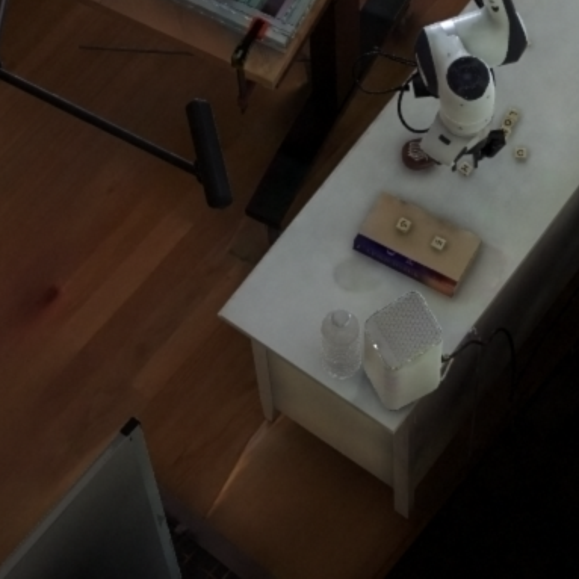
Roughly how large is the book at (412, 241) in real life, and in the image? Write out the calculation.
Actual size ~ 19.4 cm
Edge pixels: (367, 218), (468, 269)
Size in the image = sqrt((468 - 367)**2 + (269 - 218)**2) = 113 px
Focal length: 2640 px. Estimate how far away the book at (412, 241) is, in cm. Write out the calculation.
Depth = focal length * actual size / size in the image = 2640 * 19.4 / 113 = 453.2 cm
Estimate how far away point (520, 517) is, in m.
4.93
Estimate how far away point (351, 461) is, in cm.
496.4
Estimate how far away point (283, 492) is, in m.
4.93
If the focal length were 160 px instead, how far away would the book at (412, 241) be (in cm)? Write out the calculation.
Depth = focal length * actual size / size in the image = 160 * 19.4 / 113 = 27.5 cm
